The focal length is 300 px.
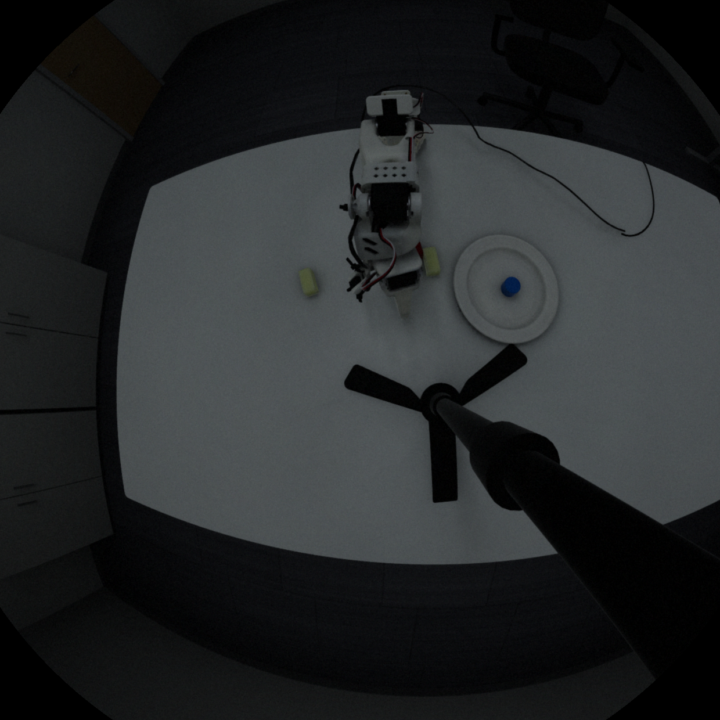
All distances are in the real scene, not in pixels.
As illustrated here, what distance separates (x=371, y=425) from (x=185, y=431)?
35.5cm

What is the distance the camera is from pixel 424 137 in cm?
42.9

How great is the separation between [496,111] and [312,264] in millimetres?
1620

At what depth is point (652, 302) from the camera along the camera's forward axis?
0.359 m

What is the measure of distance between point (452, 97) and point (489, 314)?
1653mm

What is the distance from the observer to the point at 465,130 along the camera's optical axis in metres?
0.439

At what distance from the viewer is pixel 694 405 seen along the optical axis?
0.324m

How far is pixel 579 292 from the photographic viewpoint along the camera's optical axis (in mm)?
391

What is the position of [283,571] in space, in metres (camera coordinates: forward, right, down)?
(1.172, -0.369, 1.020)

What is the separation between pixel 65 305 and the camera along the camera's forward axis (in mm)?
1158

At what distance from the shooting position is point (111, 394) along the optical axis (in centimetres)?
143.3

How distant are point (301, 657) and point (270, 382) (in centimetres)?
183.3

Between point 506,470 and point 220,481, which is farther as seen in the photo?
point 220,481

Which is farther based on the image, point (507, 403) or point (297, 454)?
point (297, 454)

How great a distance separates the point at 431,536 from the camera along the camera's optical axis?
1.335 feet

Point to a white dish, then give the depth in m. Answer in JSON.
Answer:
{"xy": [531, 303], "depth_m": 0.404}

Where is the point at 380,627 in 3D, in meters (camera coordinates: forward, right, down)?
(1.070, 0.103, 1.329)

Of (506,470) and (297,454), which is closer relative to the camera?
(506,470)
